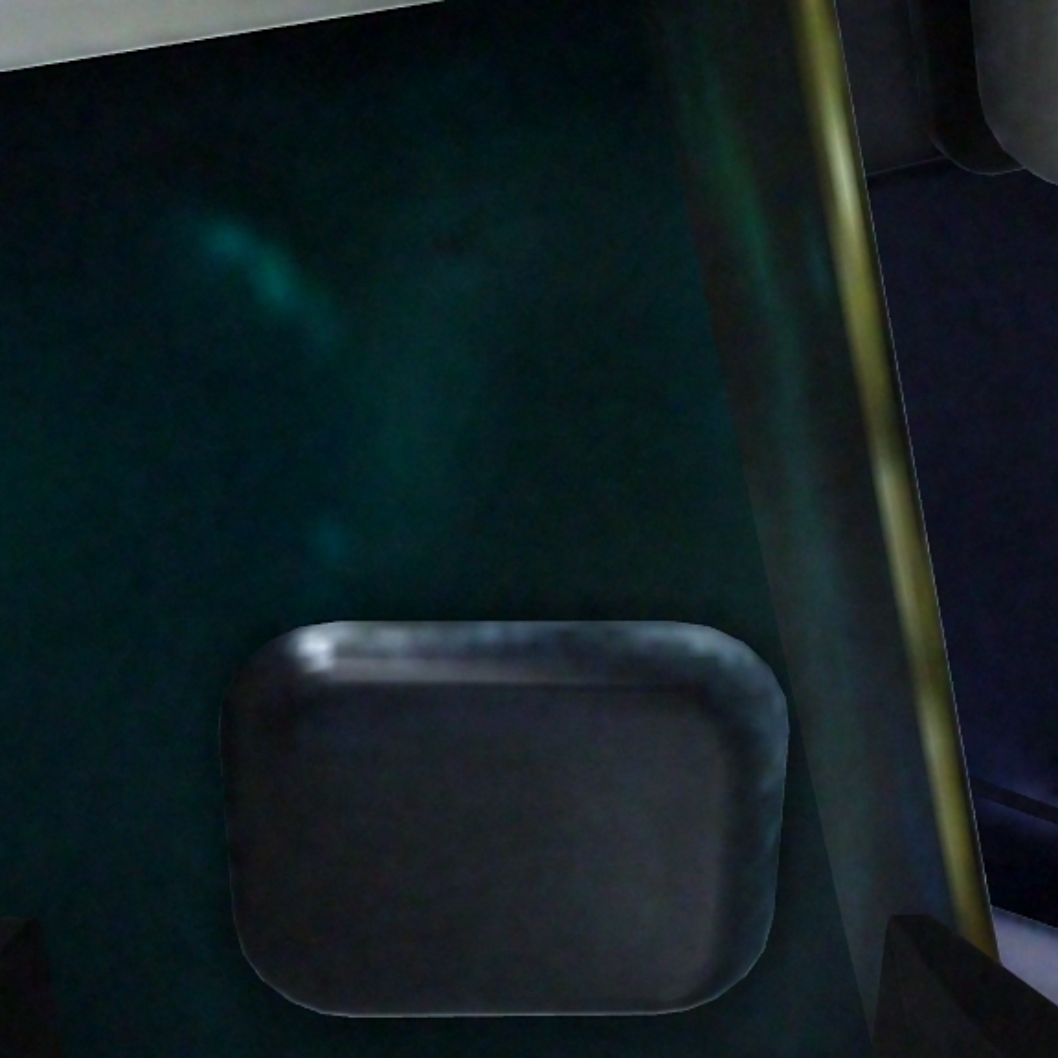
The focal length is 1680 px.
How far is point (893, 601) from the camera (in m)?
0.133
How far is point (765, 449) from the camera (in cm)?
12.7
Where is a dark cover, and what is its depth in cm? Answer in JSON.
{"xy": [592, 886], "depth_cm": 13.8}
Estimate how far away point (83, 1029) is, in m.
0.149
